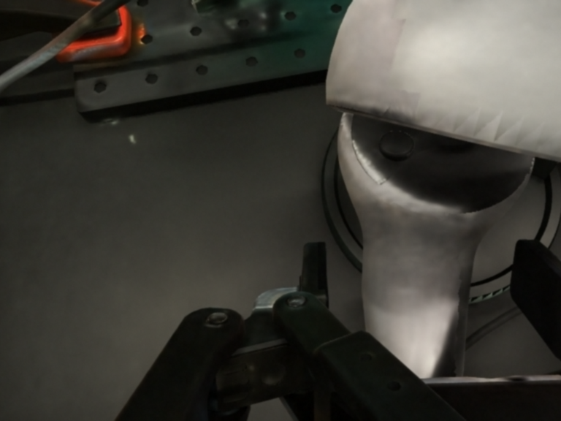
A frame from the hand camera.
which direction should the robot hand go, and how much, to face the spot at pixel x=77, y=296 straight on
In inches, please. Number only. Count right and up as positive.

[-5.6, -1.4]

Tell me how the hand must move, in its own frame, to be at the spot at pixel x=52, y=289. In inches, please. Number only. Count right and up and forward as positive.

[-6.0, -1.3, 1.6]

remaining TCP advance to the spot at pixel x=77, y=296 (inches)? Number only.

1.5

